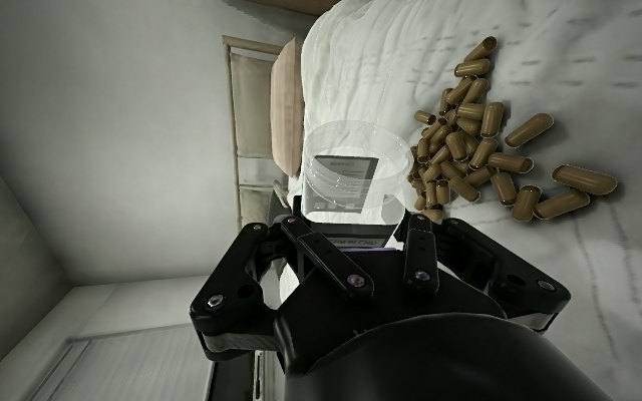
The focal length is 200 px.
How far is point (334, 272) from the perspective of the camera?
7.9 cm

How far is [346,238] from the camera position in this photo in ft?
0.439

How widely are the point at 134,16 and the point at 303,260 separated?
1.947 meters

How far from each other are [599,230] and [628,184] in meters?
0.028

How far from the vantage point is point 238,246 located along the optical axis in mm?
98

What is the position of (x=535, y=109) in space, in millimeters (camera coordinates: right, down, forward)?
(150, -64, 144)

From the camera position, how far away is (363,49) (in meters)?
0.375

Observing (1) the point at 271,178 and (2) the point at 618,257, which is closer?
(2) the point at 618,257

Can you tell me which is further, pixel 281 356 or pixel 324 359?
pixel 281 356

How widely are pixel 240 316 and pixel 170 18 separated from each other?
1.899m

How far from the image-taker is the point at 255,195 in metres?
1.618

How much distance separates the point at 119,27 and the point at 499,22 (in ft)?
6.400

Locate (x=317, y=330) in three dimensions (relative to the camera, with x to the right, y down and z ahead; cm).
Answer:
(-0.1, 4.1, 6.5)

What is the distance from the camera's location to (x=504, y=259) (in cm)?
9.3

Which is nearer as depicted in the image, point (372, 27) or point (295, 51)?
point (372, 27)

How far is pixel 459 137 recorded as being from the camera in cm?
17.9

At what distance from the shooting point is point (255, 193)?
5.319 ft

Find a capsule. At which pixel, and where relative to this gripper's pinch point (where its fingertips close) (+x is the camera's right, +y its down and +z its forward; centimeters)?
[498,180], offset (12.0, -1.7, -1.5)

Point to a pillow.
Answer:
[285,87]
